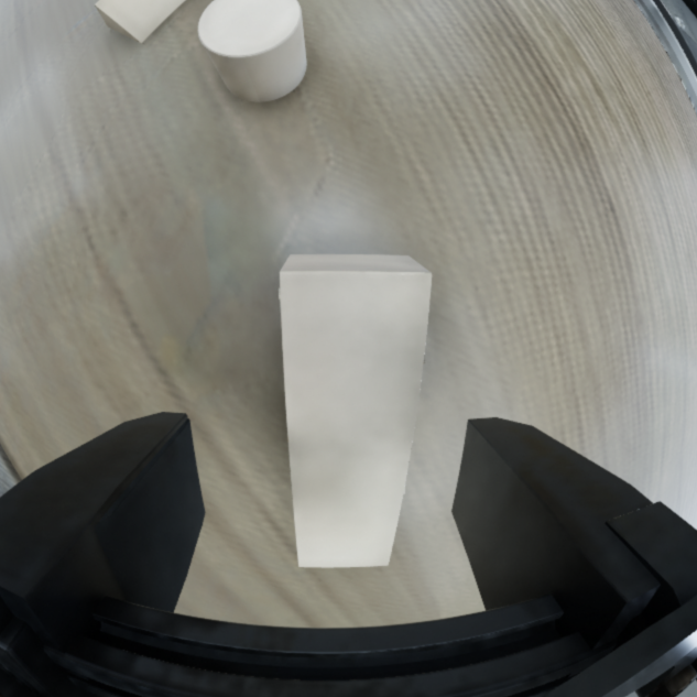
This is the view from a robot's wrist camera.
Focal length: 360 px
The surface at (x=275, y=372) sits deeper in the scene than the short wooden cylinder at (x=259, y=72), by 41 millimeters.
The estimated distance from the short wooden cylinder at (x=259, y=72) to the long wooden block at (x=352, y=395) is 90 millimeters.
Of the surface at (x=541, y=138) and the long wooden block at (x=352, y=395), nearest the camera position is the long wooden block at (x=352, y=395).
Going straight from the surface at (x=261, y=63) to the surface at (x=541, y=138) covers 100 millimeters.
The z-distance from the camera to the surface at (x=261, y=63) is 74 millimeters.
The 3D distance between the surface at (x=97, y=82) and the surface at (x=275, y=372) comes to 136 millimeters.
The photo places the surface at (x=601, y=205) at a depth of 112 millimeters.
